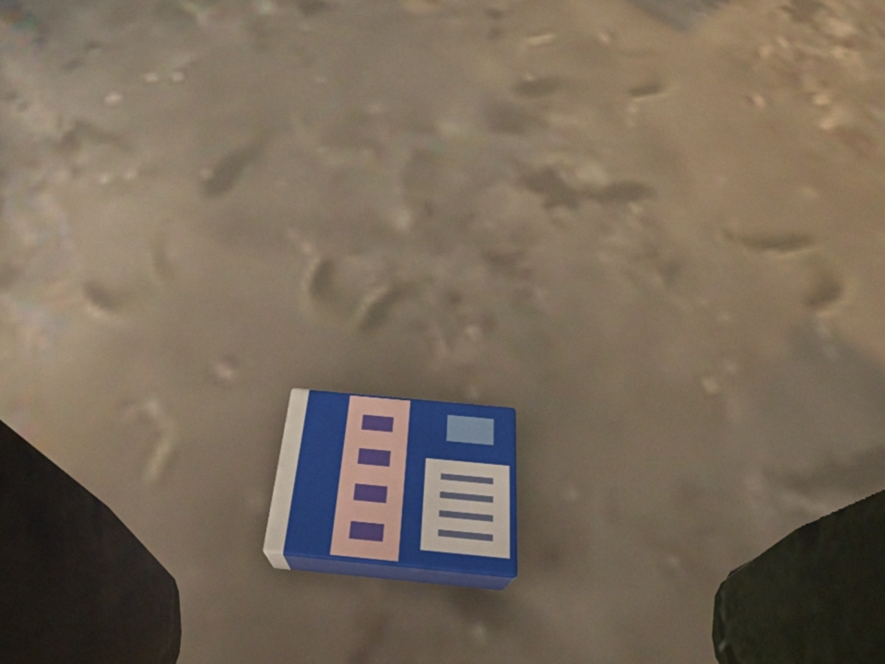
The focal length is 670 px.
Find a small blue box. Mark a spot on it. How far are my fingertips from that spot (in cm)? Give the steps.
Where the fingertips would meet: pixel (440, 564), depth ≈ 9.2 cm
Small blue box: pixel (407, 492), depth ≈ 15.2 cm
Forward = object depth - fingertip depth = 15.2 - 9.2 = 6.0 cm
Right of the fingertips ≈ -0.2 cm
Down from the fingertips ≈ 0.5 cm
Distance = sqrt(forward^2 + right^2 + down^2) = sqrt(6.0^2 + (-0.2)^2 + 0.5^2) = 6.0 cm
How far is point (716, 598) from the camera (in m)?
0.092
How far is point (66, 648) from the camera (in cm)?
6.2
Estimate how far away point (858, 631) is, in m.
0.064
